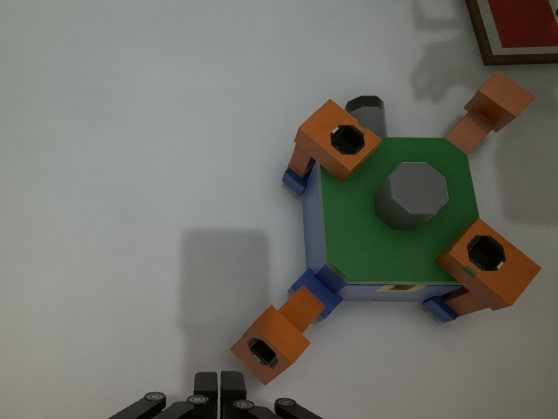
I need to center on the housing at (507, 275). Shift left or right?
right
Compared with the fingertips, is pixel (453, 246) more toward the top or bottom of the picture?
top
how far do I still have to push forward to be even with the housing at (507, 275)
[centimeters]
~1.8 centimeters
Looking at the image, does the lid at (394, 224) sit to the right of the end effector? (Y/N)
Y
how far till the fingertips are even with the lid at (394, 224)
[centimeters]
~3.6 centimeters
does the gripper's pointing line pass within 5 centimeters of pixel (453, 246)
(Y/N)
N
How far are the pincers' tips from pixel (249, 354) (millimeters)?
~34 millimeters
